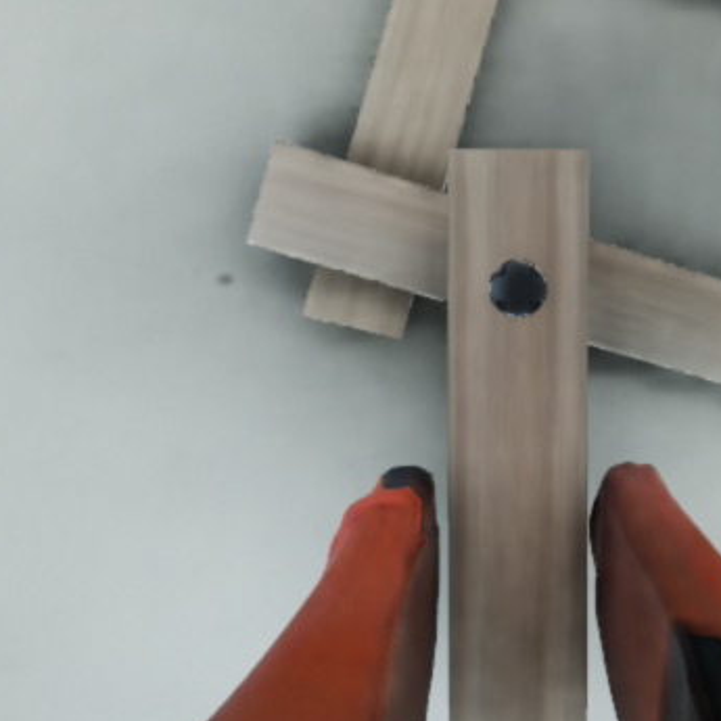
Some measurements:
Camera distance of the plain wooden stick at column 707, row 341? Answer: 5.0 inches.
Check whether the point at column 667, row 711 lies at a greater depth than the point at column 285, row 291. Write 1 for yes and 0 for no. Answer: 0
What's the range from the camera to the point at column 676, row 153? Answer: 5.3 inches.
